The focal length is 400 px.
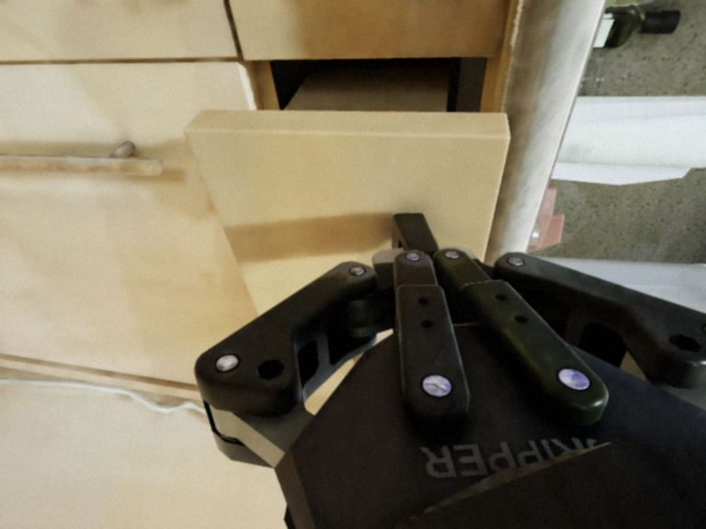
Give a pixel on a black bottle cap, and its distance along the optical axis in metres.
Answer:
(671,20), 0.579 metres

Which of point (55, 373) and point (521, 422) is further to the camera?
point (55, 373)

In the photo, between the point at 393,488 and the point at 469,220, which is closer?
the point at 393,488

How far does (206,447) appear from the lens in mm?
510

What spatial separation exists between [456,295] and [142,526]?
0.526 meters

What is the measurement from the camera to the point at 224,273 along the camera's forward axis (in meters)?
0.345

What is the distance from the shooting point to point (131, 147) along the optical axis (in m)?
0.261

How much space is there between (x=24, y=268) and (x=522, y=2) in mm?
488

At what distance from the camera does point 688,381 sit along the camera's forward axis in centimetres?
8.4

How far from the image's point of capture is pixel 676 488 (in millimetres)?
37

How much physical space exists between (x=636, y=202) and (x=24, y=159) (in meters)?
1.005

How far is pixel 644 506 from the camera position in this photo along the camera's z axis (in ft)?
0.117

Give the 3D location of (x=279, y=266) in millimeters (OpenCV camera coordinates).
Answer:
(-38, 1, 208)

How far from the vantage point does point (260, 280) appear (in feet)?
0.722

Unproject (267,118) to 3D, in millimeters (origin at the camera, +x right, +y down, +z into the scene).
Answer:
(-35, -59, 160)

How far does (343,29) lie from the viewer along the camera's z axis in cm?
18.6

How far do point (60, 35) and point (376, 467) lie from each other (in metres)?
0.275

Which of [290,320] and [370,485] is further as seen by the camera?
[290,320]
